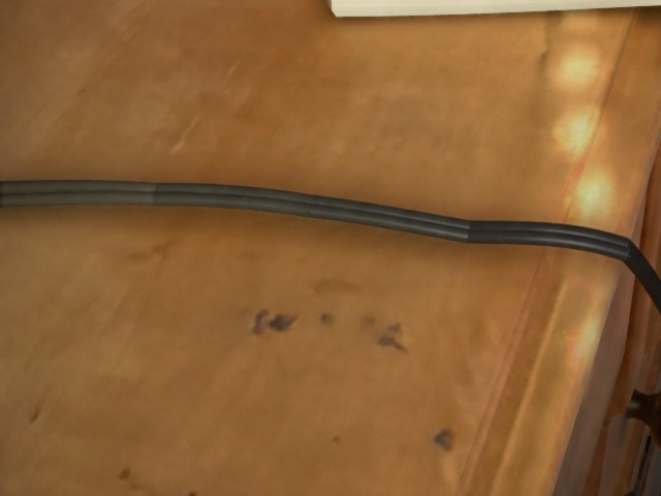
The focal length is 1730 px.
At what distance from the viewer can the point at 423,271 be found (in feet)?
1.28

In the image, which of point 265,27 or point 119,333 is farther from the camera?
point 265,27

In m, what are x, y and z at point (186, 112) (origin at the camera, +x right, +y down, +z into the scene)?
(-0.036, -0.034, 0.434)

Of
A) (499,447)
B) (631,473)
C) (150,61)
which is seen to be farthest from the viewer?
(631,473)

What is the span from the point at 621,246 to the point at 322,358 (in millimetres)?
72

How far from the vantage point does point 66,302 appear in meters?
0.38

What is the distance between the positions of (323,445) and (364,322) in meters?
0.04

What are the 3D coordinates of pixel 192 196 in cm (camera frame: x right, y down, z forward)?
(-3.1, -1.2, 39.5)

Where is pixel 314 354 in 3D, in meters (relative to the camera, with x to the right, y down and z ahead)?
(-0.003, 0.023, 0.370)

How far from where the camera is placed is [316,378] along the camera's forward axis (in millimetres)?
365

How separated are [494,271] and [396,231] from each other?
0.03 metres

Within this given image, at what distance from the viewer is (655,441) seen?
2.320ft

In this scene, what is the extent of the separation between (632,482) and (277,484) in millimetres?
525

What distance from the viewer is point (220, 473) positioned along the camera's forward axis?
34.6 cm

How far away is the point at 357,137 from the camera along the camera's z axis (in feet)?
1.40

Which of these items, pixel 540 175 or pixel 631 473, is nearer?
pixel 540 175

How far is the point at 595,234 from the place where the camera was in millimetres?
385

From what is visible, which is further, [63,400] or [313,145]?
[313,145]

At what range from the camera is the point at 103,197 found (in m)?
0.40

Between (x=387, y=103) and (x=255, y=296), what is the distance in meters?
0.08

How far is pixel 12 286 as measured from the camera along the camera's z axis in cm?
38.7

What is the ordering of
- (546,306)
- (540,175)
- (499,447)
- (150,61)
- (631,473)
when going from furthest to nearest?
1. (631,473)
2. (150,61)
3. (540,175)
4. (546,306)
5. (499,447)
